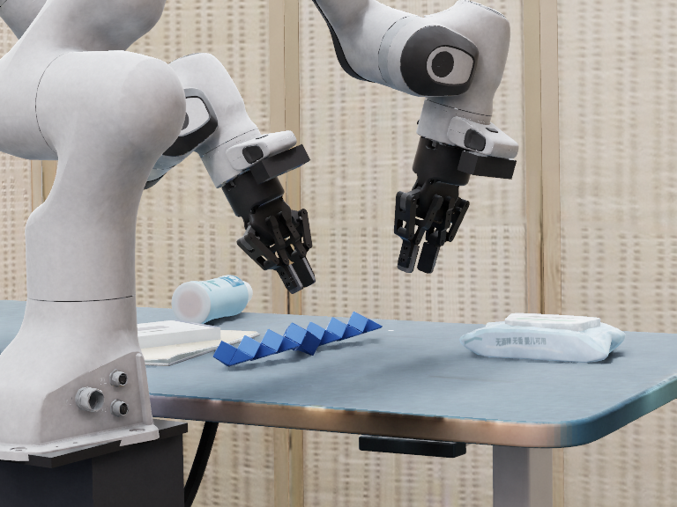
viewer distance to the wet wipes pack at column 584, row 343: 2.26 meters
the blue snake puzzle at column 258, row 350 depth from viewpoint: 2.28 meters
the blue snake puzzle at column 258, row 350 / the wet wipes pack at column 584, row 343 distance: 0.41 meters
